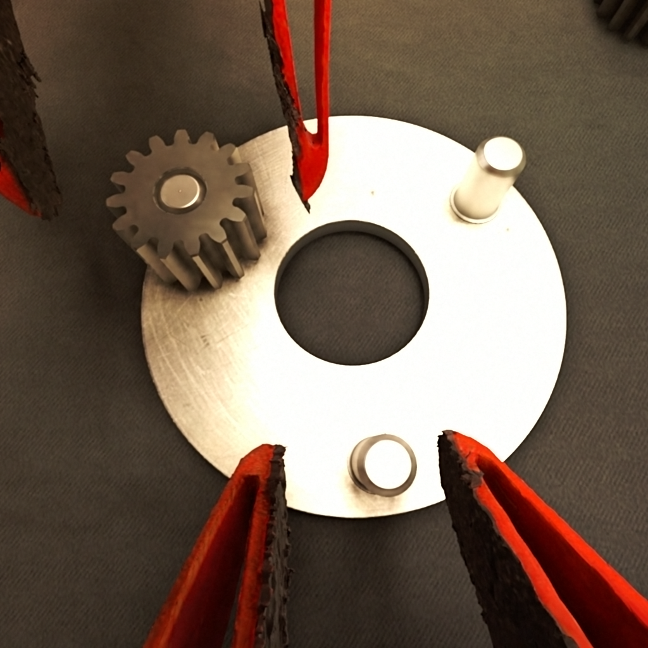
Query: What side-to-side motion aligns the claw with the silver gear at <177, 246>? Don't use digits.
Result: Five centimetres left
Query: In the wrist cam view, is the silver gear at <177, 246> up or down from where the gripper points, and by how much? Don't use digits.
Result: Four centimetres up
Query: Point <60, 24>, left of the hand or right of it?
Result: Left
